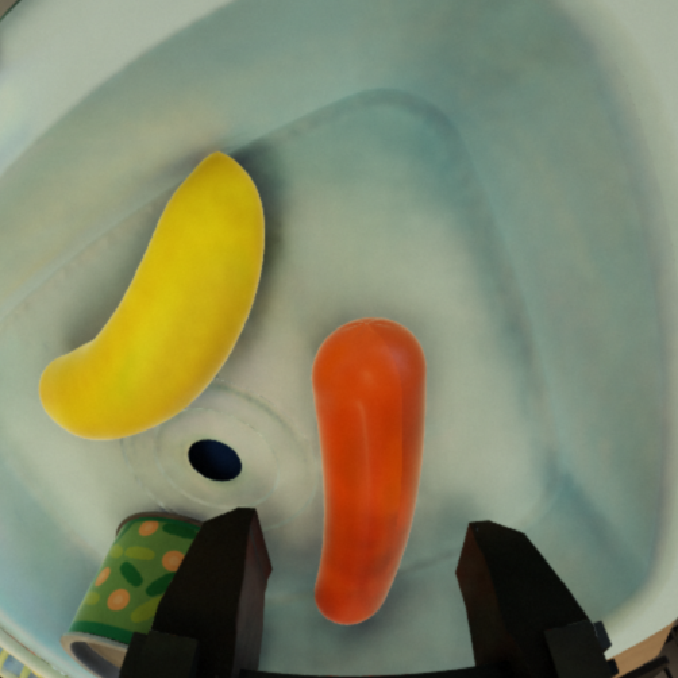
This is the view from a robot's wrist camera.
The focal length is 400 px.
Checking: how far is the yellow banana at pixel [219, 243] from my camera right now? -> 7.1 cm.
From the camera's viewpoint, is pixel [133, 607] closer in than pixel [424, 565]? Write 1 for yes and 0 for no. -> 1
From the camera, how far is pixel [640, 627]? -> 7.5 cm.
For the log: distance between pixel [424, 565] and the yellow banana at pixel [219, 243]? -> 13.5 cm.
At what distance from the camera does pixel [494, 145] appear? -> 6.7 cm.
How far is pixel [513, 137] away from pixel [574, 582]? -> 12.7 cm.
